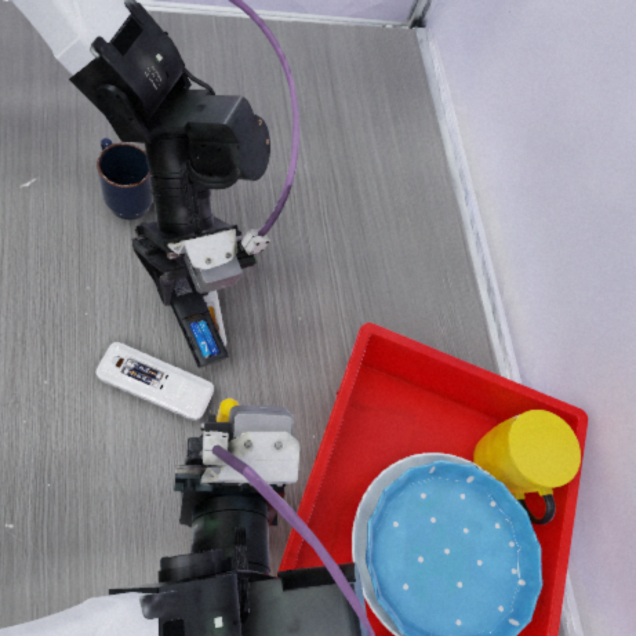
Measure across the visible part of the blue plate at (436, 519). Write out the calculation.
Real size: about 19.2 cm
Opposite edges: (372, 583), (536, 536)
Size in pixels = sqrt((536 - 372)^2 + (583 - 536)^2) = 171 px
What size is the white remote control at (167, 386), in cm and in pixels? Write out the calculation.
Real size: about 13.2 cm
Opposite edges: (102, 358), (208, 404)
Size in pixels = sqrt((208 - 102)^2 + (404 - 358)^2) = 116 px
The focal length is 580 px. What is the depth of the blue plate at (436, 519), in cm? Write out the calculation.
Distance = focal length * real size / size in pixels = 580 * 19.2 / 171 = 65.1 cm
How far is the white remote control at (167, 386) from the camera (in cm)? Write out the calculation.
Distance = focal length * real size / size in pixels = 580 * 13.2 / 116 = 66.0 cm
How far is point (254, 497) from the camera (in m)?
0.422
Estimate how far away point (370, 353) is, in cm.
71.0
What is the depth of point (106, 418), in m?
0.661
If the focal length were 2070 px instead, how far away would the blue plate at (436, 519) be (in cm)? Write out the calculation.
Distance = focal length * real size / size in pixels = 2070 * 19.2 / 171 = 232.4 cm
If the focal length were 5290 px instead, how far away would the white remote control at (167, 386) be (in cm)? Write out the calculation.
Distance = focal length * real size / size in pixels = 5290 * 13.2 / 116 = 602.0 cm
